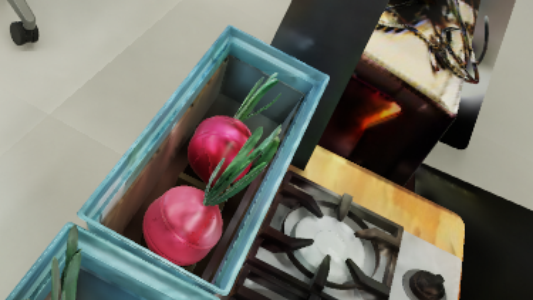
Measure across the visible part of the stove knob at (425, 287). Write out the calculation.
Real span ≈ 3.5 cm
Edges: (409, 287), (444, 287)
Span in pixels = 444 - 409 = 35 px
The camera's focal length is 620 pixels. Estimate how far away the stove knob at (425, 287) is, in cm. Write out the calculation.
Distance from the camera = focal length * real span / span in pixels = 620 * 3.5 / 35 = 62.0 cm
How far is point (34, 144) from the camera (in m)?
1.38
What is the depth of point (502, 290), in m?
1.21
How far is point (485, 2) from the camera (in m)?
1.53
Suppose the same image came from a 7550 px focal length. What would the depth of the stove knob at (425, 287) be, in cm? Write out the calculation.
Distance from the camera = focal length * real span / span in pixels = 7550 * 3.5 / 35 = 755.0 cm
